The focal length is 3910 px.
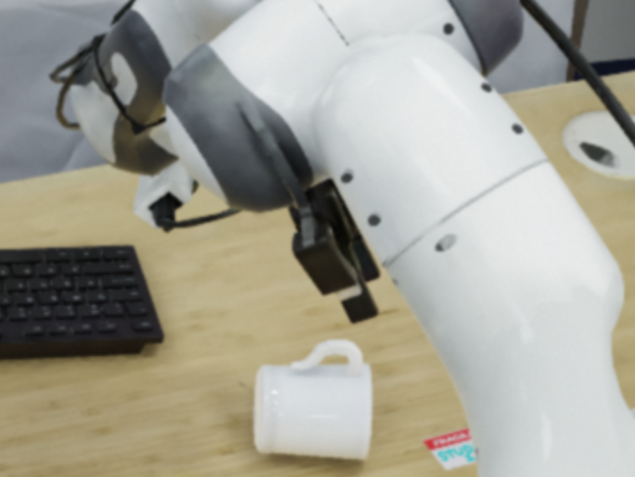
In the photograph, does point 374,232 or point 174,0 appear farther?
point 174,0

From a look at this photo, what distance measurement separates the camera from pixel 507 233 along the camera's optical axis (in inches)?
83.17

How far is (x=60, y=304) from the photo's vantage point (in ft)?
9.970

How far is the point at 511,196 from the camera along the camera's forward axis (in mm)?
2119

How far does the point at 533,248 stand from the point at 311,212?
2.218 ft

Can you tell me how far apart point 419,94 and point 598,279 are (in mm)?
140

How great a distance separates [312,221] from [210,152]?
563 millimetres

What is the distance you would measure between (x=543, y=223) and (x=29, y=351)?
3.112ft

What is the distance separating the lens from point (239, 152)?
7.230ft

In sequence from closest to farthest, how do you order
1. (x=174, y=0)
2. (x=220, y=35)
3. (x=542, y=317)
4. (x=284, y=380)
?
(x=542, y=317) → (x=220, y=35) → (x=174, y=0) → (x=284, y=380)

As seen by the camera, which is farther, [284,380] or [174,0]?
[284,380]

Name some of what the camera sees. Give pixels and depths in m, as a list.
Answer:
- white mug [338, 414]: 2.919 m

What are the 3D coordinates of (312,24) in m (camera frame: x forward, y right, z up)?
(2.214, -0.003, 0.121)

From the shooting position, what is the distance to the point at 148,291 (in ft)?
10.063

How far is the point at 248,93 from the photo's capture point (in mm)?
2203

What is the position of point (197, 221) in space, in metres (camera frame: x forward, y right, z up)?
(2.685, -0.082, 0.012)

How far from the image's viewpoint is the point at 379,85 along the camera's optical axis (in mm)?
2132

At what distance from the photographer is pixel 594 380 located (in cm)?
209.4
